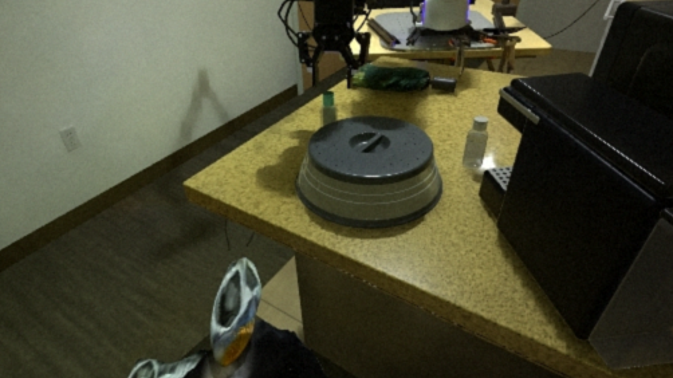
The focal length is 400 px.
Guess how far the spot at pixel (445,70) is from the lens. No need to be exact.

1.18 meters

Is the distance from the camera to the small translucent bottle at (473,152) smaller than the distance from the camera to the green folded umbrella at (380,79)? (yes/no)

Yes

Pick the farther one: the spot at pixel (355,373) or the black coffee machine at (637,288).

The spot at pixel (355,373)

